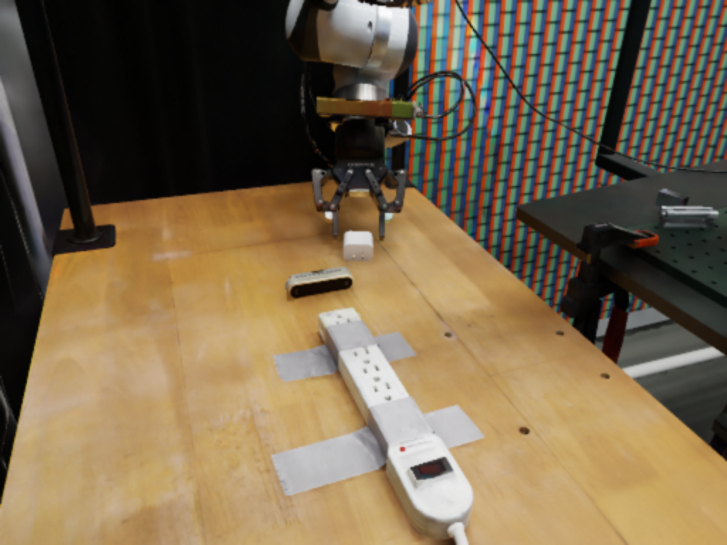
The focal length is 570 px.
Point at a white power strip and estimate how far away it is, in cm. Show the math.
Position in the image: (421, 505)
Edge pixels: (408, 439), (453, 530)
Size in the image = sqrt((453 - 408)^2 + (530 - 439)^2) = 102 px
Physical size: about 8.4 cm
Distance = focal length * physical size / size in the image = 570 * 8.4 / 102 = 46.9 cm
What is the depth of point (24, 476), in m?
0.485
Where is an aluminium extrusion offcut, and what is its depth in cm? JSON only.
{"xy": [683, 215], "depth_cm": 72.1}
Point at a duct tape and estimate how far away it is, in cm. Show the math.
Position in the image: (401, 423)
Edge pixels: (275, 467), (462, 411)
Size in the image = sqrt((462 - 275)^2 + (467 - 411)^2) = 195 px
Physical size: about 18.5 cm
Distance = focal length * physical size / size in the image = 570 * 18.5 / 195 = 54.1 cm
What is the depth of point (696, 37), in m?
1.443
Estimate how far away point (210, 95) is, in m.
0.987
